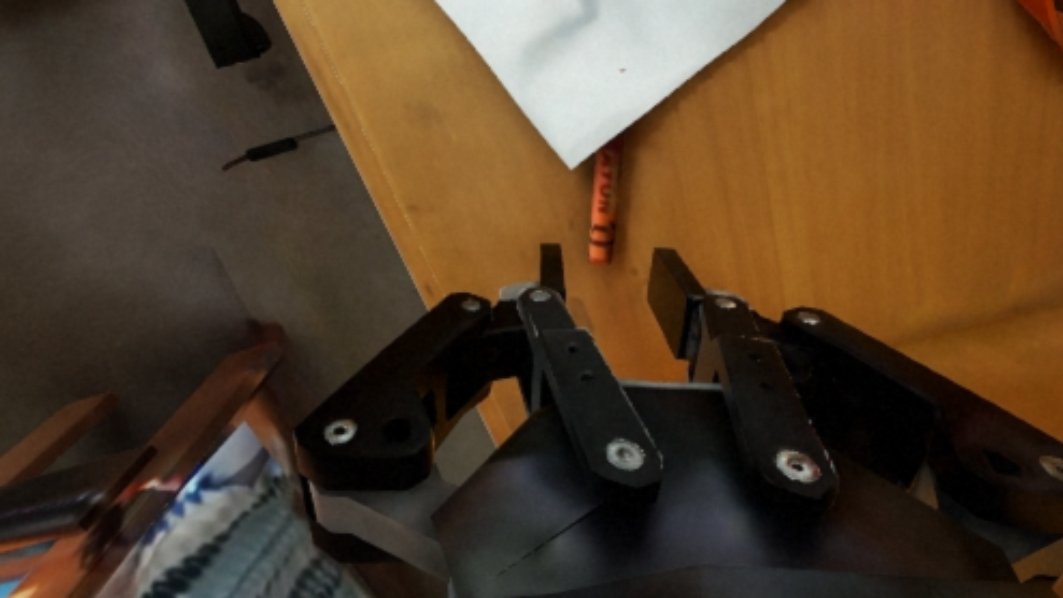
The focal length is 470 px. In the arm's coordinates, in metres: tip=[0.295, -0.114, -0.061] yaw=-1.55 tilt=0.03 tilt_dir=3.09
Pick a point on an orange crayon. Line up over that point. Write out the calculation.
Orange crayon: pixel (605, 237)
Spot straight below the gripper: (596, 248)
Error right in the image: about 0.003 m
Error up in the image: about 0.005 m
Image right, in the arm's axes = (cos(yaw), sin(yaw)) = (cos(-1.55), sin(-1.55)) = (0.021, -1.000)
Image up, in the arm's axes = (-sin(yaw), cos(yaw)) = (1.000, 0.021)
Move = error right * image right + error up * image up = 0.003 * (0.021, -1.000) + 0.005 * (1.000, 0.021) = (0.005, -0.003) m
New position = tip + move = (0.295, -0.114) + (0.005, -0.003) = (0.300, -0.117) m
Length of the move = sqrt(0.005^2 + (-0.003)^2) = 0.006 m
Lined up before the move (within 0.02 m)? 0.006 < 0.02, so yes
